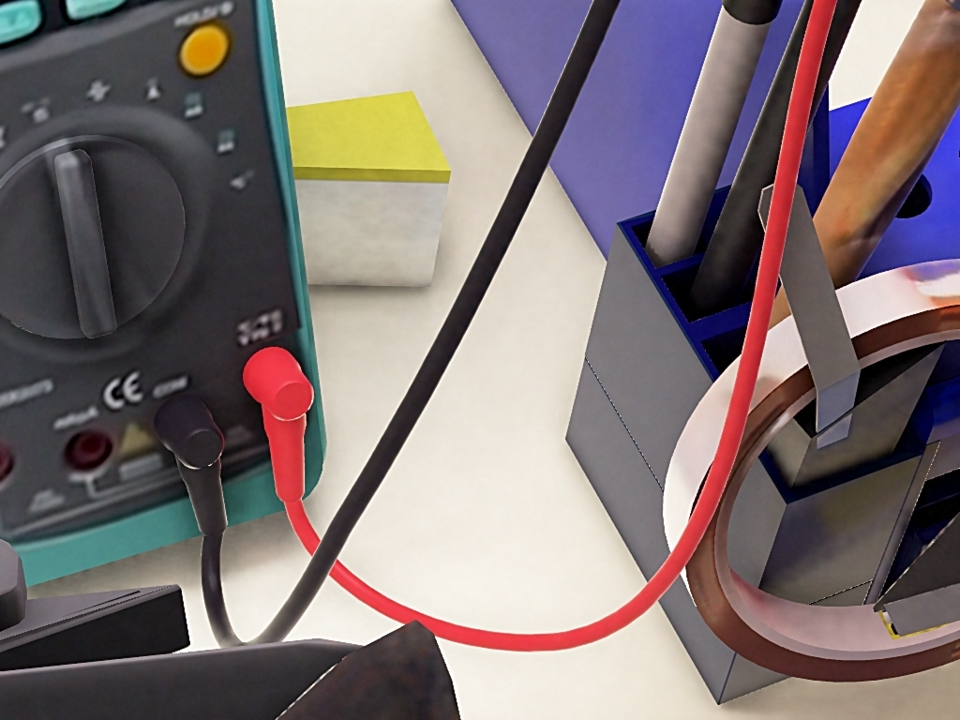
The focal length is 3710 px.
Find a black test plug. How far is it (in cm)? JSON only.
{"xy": [176, 423], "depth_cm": 68.5}
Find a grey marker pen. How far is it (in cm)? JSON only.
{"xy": [721, 78], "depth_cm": 64.5}
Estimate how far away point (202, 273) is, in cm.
68.2
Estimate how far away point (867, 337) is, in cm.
62.6
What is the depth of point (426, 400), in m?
0.59
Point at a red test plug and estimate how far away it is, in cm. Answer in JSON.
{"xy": [282, 406], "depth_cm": 68.6}
